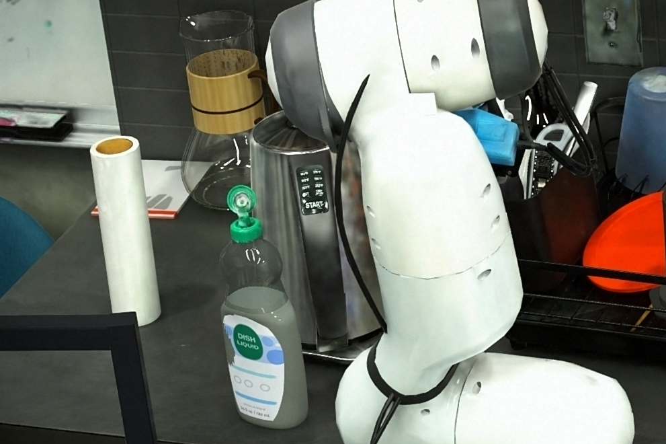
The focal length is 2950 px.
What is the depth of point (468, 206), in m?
2.255
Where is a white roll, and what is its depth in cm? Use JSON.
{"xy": [122, 210], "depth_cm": 313.3}
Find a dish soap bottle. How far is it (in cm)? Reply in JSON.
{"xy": [265, 395], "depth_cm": 295.4}
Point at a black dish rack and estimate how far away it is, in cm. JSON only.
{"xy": [648, 278], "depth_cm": 291.8}
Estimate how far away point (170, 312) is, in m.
3.220
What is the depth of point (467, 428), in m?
2.385
